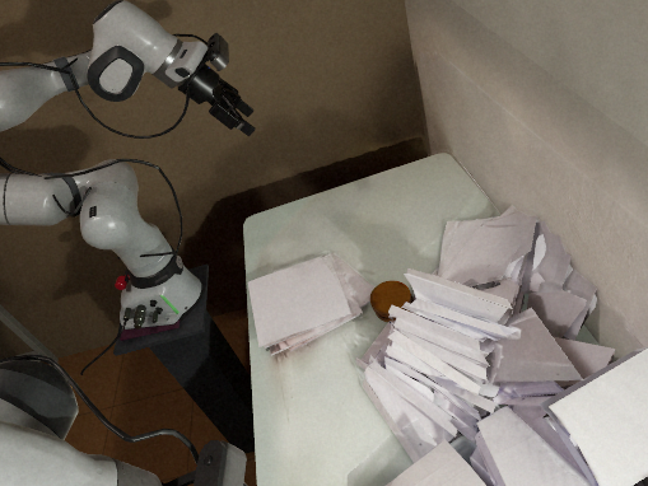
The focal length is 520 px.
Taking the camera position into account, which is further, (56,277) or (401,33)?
(56,277)

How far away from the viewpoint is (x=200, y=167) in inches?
70.17

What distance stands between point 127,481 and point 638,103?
27.40 inches

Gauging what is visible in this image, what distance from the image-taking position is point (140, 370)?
2.212 meters

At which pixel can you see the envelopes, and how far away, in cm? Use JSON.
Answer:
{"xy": [535, 347], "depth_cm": 85.1}

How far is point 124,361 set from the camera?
7.449 feet

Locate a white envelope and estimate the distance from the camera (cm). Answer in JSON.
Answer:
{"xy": [630, 421], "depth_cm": 69.9}

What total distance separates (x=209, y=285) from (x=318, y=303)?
3.569 ft

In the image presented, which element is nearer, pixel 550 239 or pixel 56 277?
pixel 550 239

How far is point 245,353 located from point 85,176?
47.22 inches

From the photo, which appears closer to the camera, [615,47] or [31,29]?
[615,47]

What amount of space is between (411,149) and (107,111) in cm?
102.7

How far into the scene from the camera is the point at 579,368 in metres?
0.855

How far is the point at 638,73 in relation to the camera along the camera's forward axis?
0.620 m

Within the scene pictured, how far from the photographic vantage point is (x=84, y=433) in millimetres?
2064

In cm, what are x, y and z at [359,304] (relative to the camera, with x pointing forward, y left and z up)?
(119.9, -8.1, -14.0)

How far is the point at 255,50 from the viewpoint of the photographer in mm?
1525

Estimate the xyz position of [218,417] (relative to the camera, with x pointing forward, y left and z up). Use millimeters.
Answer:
(1651, 334, -547)

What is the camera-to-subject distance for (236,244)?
2.047 meters
